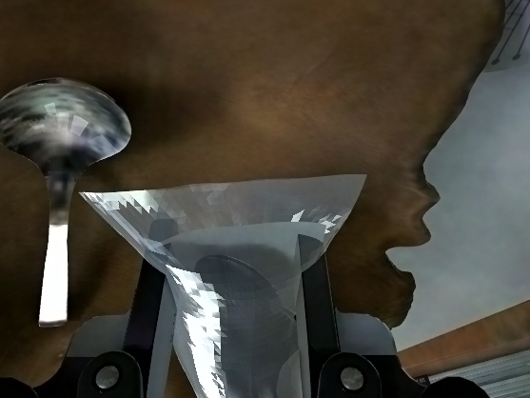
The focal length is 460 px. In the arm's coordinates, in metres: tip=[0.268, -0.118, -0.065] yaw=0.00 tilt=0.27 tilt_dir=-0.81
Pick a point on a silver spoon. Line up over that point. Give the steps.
Silver spoon: pixel (62, 115)
Going straight down, the gripper lands at: (223, 165)
Gap right in the picture ≈ -0.041 m
Gap up in the picture ≈ 0.029 m
Picture right, in the arm's axes = (cos(yaw), sin(yaw)) = (cos(0.00), sin(0.00)) = (1.000, 0.000)
Picture up, in the arm's axes = (-sin(yaw), cos(yaw)) = (0.000, 1.000)
Move = gap right × picture right + gap up × picture up = -0.041 × (1.000, 0.000) + 0.029 × (0.000, 1.000) = (-0.041, 0.029) m
Target = tip + move = (0.268, -0.118) + (-0.041, 0.029) = (0.227, -0.089) m
Length of the move = √((-0.041)² + 0.029²) = 0.050 m
Lined up to begin with (within 0.02 m)? 0.050 ≥ 0.02, so no
